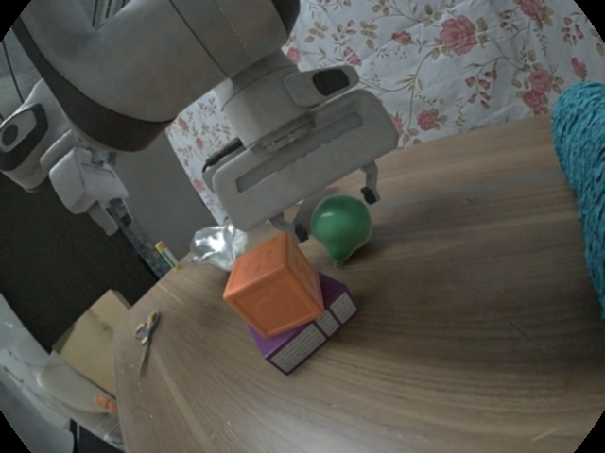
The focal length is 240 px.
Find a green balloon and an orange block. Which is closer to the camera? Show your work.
Green balloon: at (342, 230), depth ≈ 24.3 cm
Orange block: at (269, 274), depth ≈ 15.4 cm
Depths: 15.4 < 24.3
Closer: orange block
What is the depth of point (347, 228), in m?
0.242
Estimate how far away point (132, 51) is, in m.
0.084
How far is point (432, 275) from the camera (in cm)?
18.5
